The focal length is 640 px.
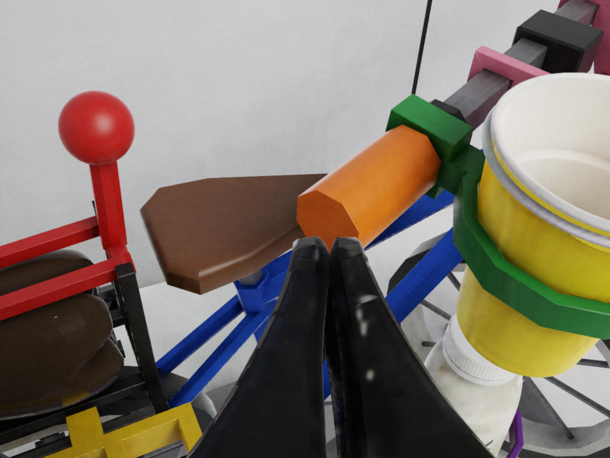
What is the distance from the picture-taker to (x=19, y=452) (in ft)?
1.50

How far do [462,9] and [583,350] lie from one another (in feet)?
1.15

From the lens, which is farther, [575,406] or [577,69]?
[575,406]

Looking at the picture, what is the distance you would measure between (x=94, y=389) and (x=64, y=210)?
26.7 centimetres

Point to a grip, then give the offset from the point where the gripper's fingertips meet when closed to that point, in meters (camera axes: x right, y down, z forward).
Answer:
[401, 180], offset (0.026, -0.024, 0.070)

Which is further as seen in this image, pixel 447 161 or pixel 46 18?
pixel 46 18

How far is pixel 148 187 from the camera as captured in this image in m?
0.50

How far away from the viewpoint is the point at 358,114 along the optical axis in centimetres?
52.9

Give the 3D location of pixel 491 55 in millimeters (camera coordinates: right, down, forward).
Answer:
(75, -69, 256)

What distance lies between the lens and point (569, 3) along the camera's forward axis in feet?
1.01

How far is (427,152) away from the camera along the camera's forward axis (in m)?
0.21

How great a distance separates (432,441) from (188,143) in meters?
0.42

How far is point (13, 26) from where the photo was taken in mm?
381

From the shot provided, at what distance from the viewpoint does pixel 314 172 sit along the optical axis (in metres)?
0.56

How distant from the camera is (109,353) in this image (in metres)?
0.25

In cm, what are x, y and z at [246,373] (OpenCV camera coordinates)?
(-0.9, 2.2, 9.7)

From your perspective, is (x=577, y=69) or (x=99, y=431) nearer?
(x=99, y=431)

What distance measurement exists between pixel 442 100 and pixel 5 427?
42.8 centimetres
